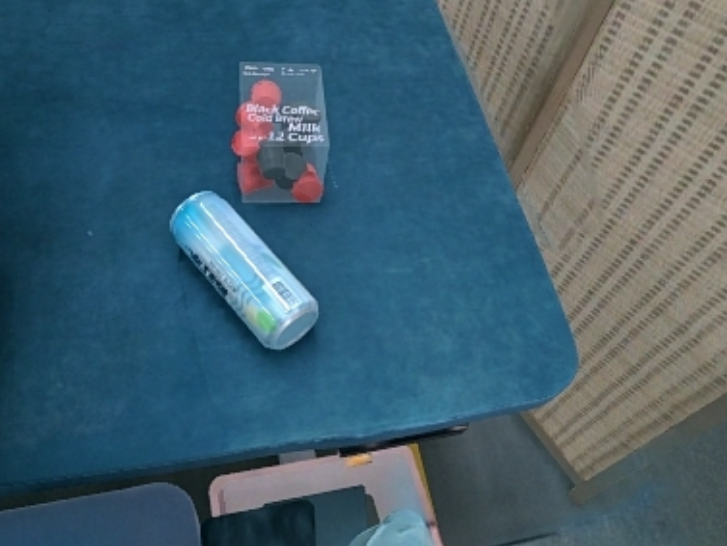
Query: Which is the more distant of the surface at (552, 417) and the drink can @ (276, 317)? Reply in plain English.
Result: I think the surface at (552, 417).
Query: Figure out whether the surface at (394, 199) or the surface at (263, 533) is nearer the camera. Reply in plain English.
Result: The surface at (394, 199) is closer to the camera.
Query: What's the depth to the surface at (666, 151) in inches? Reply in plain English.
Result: Its depth is about 31.1 inches.
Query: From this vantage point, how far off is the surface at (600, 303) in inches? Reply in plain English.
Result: 38.9 inches from the camera.
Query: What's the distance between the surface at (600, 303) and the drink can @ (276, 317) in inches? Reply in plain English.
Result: Straight line: 26.6 inches.
